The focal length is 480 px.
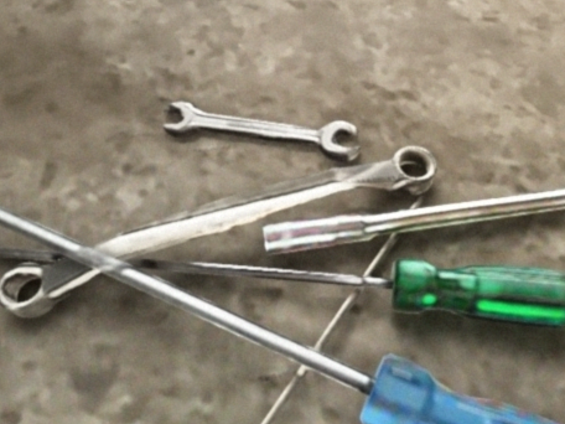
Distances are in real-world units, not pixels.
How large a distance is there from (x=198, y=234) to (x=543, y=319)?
6.33 inches

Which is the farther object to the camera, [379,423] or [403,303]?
[403,303]

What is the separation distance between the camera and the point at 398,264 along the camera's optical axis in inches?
8.36

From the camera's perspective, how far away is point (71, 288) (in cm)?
23.1

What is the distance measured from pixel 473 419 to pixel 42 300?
0.19 metres

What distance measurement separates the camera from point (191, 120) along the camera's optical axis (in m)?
0.28

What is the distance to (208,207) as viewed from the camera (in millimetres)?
231

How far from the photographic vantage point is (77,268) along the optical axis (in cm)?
22.7

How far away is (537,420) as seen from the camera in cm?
17.4

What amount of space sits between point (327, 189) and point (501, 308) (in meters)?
0.10

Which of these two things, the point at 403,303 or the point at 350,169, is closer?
the point at 403,303

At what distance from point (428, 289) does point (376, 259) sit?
1.33 inches

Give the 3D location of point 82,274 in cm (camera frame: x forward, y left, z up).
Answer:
(22.5, 8.8, -2.8)

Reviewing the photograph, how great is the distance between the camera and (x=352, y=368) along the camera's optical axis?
0.626 ft

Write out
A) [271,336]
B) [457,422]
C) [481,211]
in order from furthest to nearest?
[481,211] > [271,336] > [457,422]

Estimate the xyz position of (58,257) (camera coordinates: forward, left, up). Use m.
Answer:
(0.240, 0.105, -0.022)

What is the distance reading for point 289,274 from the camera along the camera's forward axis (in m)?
0.22

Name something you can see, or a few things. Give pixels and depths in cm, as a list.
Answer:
- small open-ended spanner (208, 122): 27.8 cm
- silver ring spanner (270, 196): 23.2 cm
- green handled screwdriver (551, 289): 19.9 cm
